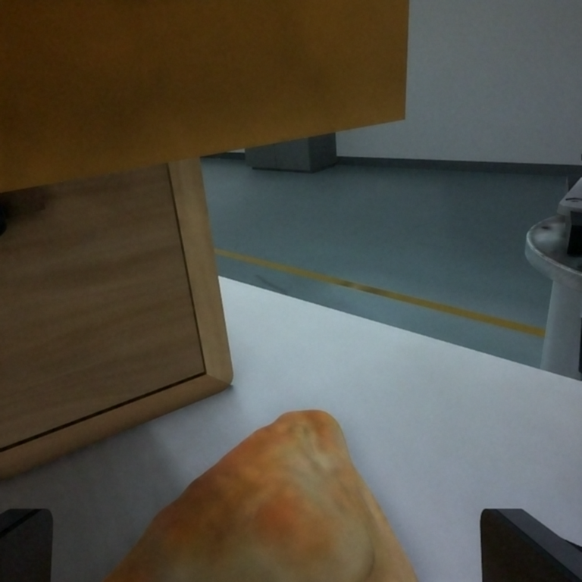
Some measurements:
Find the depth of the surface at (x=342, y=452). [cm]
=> Around 19.0cm.
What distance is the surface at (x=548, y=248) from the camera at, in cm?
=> Somewhere near 43.7cm.
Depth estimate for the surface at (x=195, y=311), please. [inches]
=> It's roughly 9.6in from the lens.
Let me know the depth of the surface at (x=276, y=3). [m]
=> Estimated at 0.062m.
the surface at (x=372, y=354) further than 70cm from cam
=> No
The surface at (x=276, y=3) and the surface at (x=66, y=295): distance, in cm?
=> roughly 18.3cm
